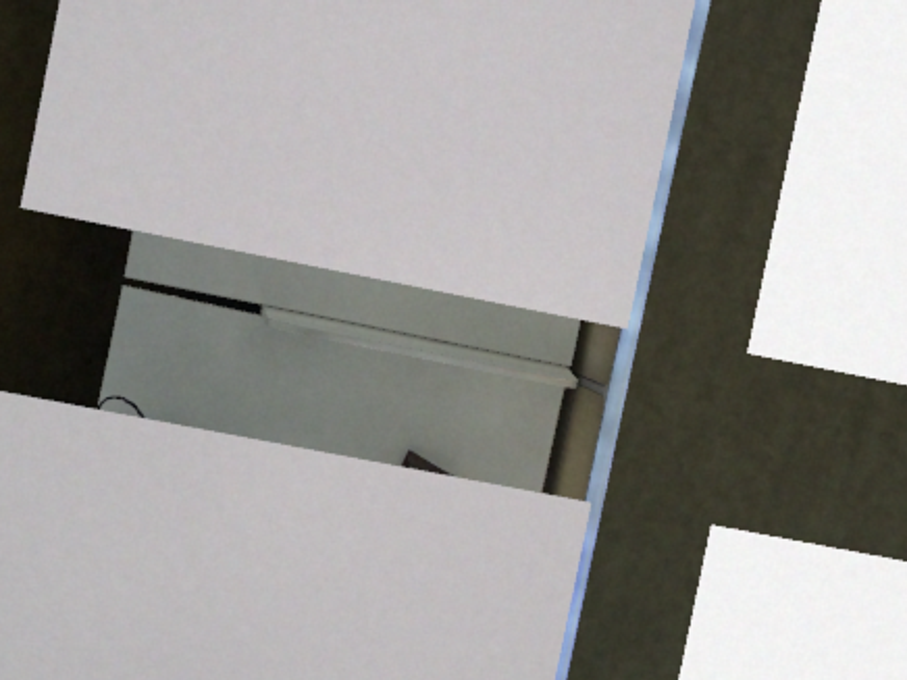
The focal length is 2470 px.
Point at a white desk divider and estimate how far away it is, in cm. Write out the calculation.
Location: (487, 356)
Opposite edges: (266, 313), (573, 374)
Size in the image = sqrt((573 - 266)^2 + (374 - 313)^2) = 313 px
Actual size: about 54.6 cm
Depth = focal length * actual size / size in the image = 2470 * 54.6 / 313 = 430.9 cm
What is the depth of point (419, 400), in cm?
439.2
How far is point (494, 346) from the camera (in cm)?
440.0
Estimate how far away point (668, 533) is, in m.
5.250
